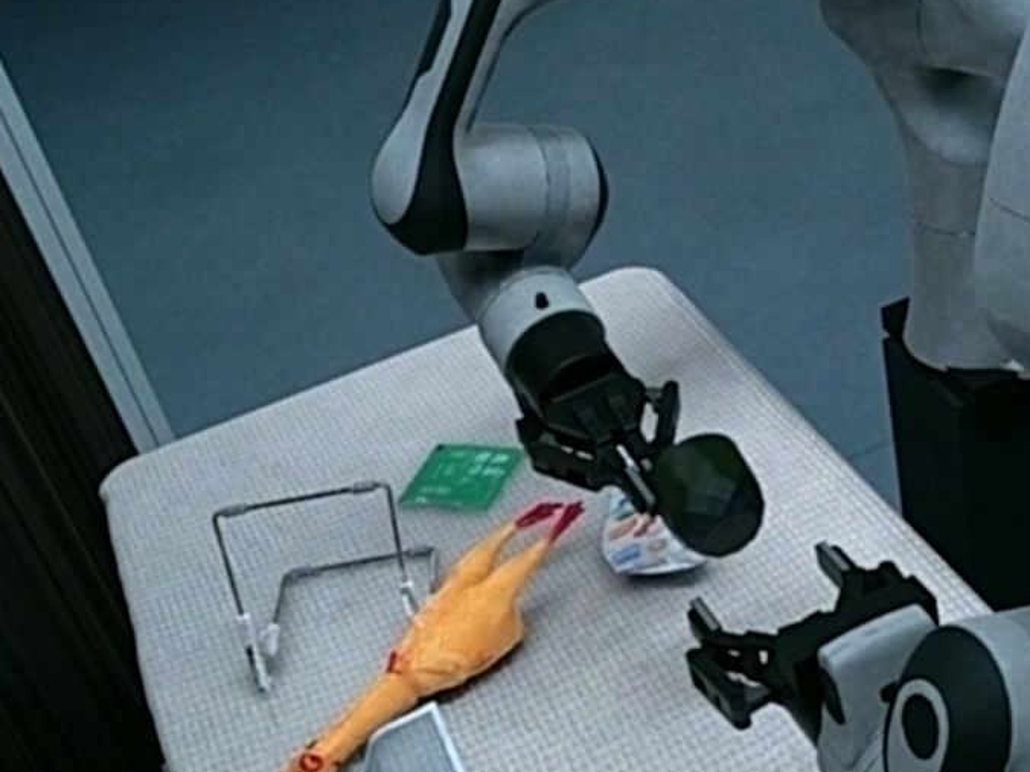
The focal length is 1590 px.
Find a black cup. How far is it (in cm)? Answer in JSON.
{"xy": [707, 475], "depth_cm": 109.7}
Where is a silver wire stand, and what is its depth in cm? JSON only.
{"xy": [268, 637], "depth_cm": 131.4}
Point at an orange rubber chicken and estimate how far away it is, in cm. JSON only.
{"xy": [444, 650], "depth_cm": 124.9}
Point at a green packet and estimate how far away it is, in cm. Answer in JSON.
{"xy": [471, 489], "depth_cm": 148.3}
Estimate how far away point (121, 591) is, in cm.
203.8
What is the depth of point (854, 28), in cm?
133.6
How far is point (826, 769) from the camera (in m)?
0.883
